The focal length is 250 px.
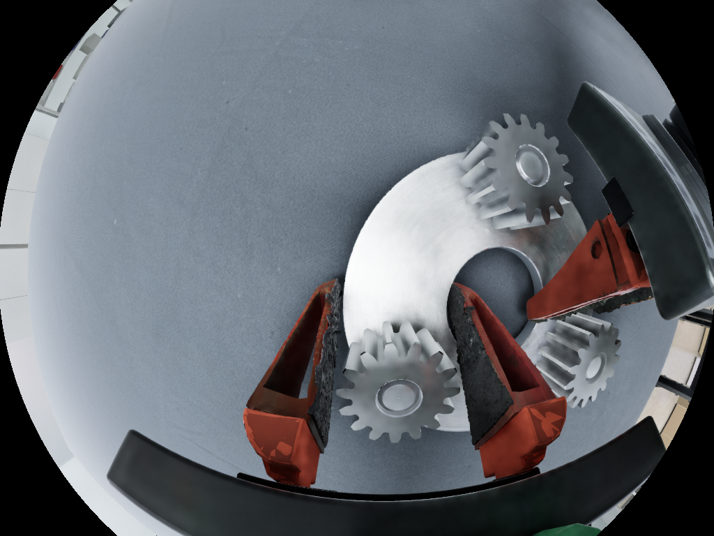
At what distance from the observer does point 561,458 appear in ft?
0.354

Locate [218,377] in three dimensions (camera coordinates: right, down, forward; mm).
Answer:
(-79, 62, 116)

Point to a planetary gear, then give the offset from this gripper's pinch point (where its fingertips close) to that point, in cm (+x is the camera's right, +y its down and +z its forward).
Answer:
(576, 347), offset (7.4, 2.1, -3.3)

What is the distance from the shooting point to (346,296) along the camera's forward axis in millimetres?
100

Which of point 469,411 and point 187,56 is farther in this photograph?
point 187,56

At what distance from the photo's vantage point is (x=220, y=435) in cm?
12.0

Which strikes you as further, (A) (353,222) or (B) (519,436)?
(A) (353,222)

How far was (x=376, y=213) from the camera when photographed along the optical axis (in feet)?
0.317

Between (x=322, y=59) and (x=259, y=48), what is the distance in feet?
0.155

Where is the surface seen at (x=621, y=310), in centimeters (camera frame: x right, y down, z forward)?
(18.4, 2.9, 9.9)

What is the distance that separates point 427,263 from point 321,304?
4.5 cm

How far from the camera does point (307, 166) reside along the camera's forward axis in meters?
0.107

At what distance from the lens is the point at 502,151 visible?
6.6 centimetres

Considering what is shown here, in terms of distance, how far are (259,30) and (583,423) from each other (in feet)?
1.212

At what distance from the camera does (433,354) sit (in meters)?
0.072

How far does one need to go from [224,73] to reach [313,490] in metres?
0.191

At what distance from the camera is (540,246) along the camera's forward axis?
0.092 meters

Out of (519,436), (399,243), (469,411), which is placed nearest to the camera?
(519,436)
